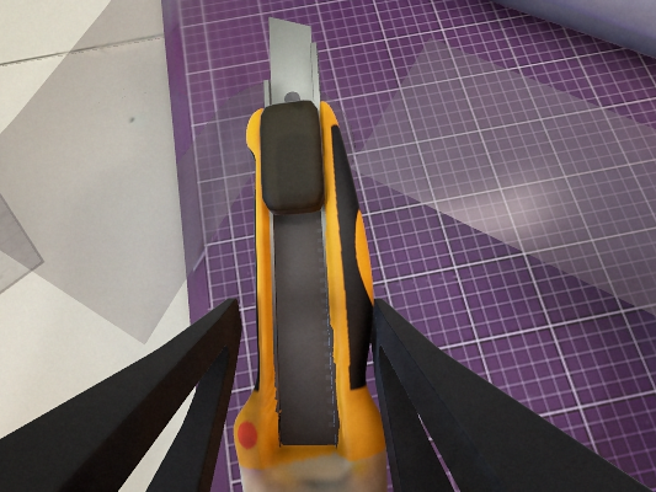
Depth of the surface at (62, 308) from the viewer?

around 201 millimeters

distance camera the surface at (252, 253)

around 209 millimeters

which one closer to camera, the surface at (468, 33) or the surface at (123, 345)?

the surface at (123, 345)

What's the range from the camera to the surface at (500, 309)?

around 204 millimeters

